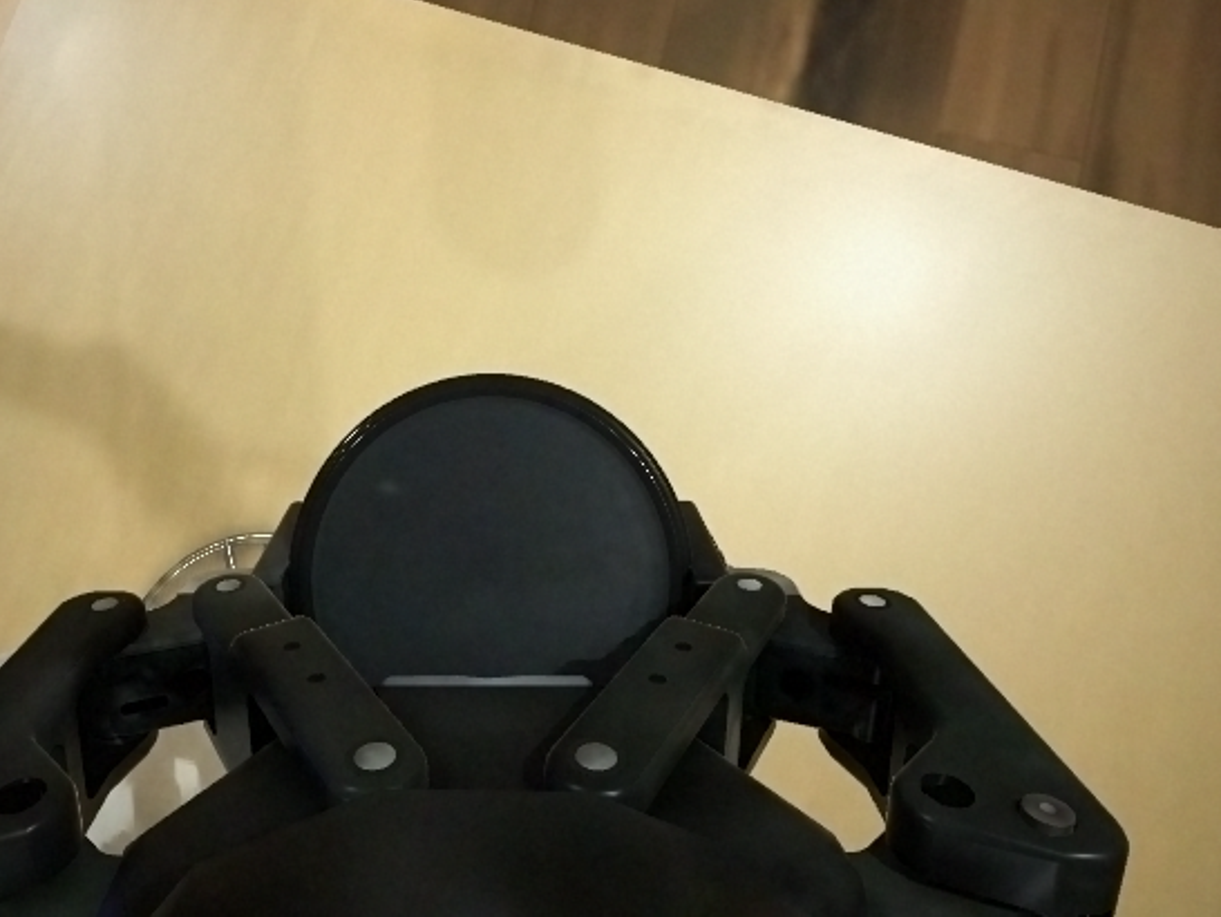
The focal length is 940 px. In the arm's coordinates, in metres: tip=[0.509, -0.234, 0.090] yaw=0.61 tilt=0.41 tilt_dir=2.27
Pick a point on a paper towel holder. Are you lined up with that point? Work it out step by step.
Paper towel holder: at (220, 544)
Where the gripper would land: (507, 524)
Offset right in the picture ≈ -0.131 m
Offset up in the picture ≈ -0.010 m
Picture right, in the arm's axes = (cos(yaw), sin(yaw)) = (cos(0.61), sin(0.61)) = (0.820, 0.573)
Picture up, in the arm's axes = (-sin(yaw), cos(yaw)) = (-0.573, 0.820)
Move = offset right * picture right + offset up * picture up = -0.131 * (0.820, 0.573) + (-0.010) * (-0.573, 0.820) = (-0.102, -0.083) m
Target = tip + move = (0.509, -0.234) + (-0.102, -0.083) = (0.407, -0.317) m
Length of the move = sqrt((-0.102)^2 + (-0.083)^2) = 0.132 m
Lined up (within 0.02 m)? 0.132 >= 0.02, so no
